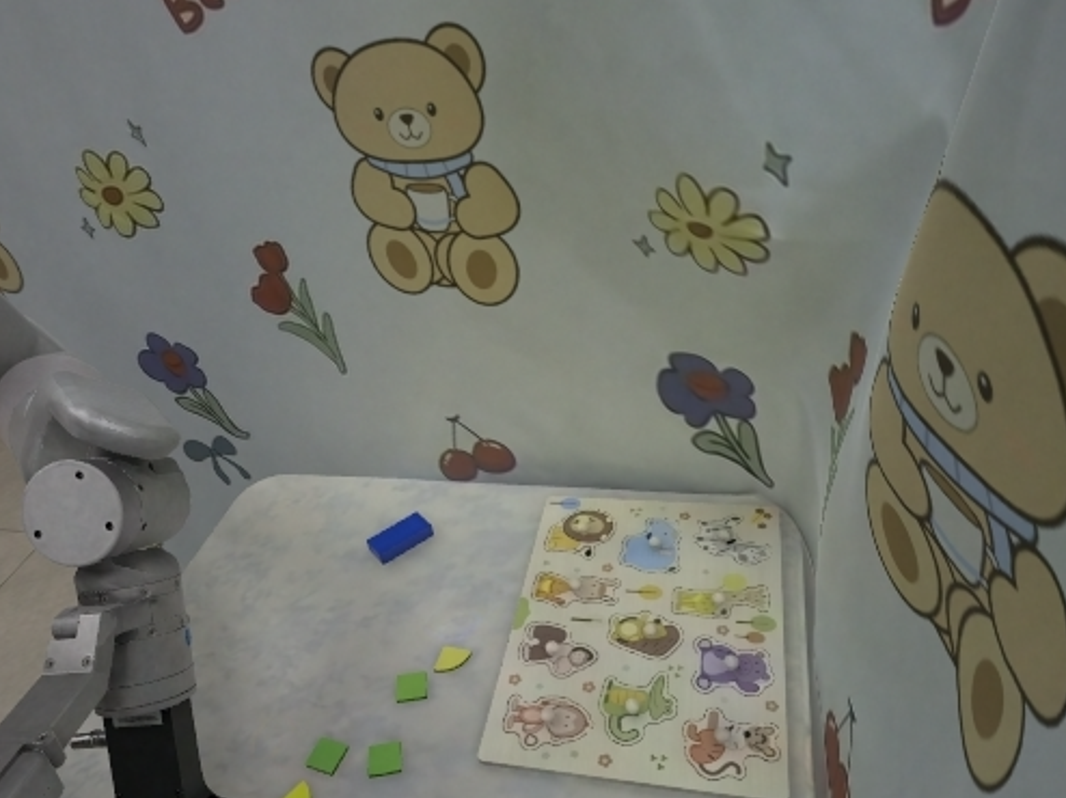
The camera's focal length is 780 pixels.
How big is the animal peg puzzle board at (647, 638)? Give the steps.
True size ≈ 22.5 cm
Edge pixels: (513, 620), (785, 657)
Size in pixels = √((785 - 513)² + (657 - 620)²) = 275 px
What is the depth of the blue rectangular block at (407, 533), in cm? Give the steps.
True size ≈ 6.4 cm
Edge pixels: (372, 554), (427, 522)
Size in pixels = √((427 - 372)² + (554 - 522)²) = 64 px
Depth = focal length · true size / size in pixels = 780 · 6.4 / 64 = 78.0 cm
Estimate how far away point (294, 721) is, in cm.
64.5
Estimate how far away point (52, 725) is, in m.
0.371
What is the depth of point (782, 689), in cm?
59.5
